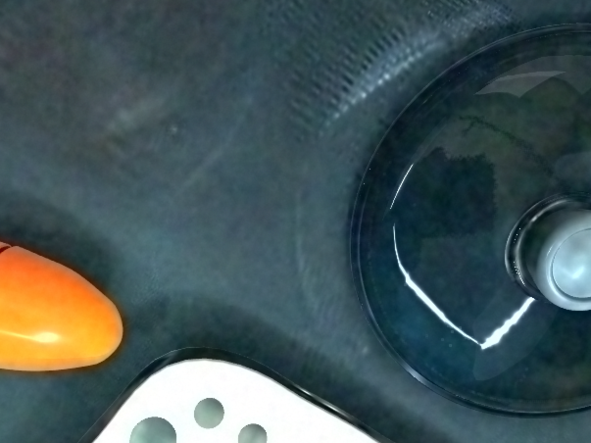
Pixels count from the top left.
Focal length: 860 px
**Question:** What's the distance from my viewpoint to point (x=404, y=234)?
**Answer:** About 9 in.

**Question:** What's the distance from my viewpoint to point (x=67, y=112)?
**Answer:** About 9 in.

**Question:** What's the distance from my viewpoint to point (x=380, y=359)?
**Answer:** About 10 in.

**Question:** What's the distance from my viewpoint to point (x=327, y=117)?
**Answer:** About 10 in.

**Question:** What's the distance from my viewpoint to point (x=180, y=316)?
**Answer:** About 10 in.

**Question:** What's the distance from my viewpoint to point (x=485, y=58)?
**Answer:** About 9 in.

